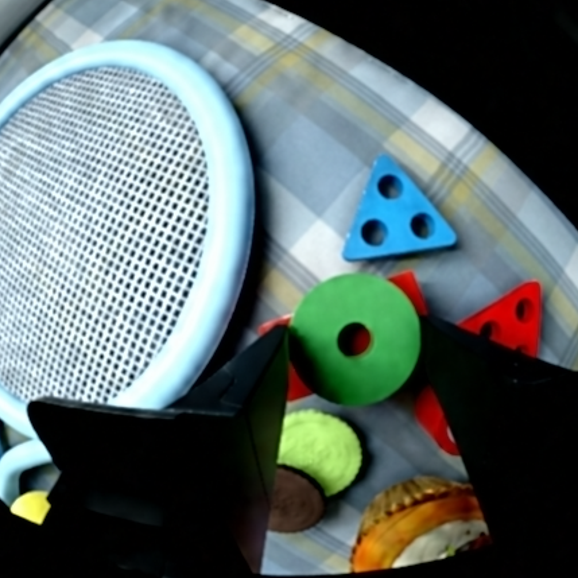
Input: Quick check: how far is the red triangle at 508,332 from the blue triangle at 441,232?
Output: My estimate is 5.6 cm.
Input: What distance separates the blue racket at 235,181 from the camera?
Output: Estimated at 13.3 cm.
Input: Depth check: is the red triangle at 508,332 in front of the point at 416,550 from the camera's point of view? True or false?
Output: false
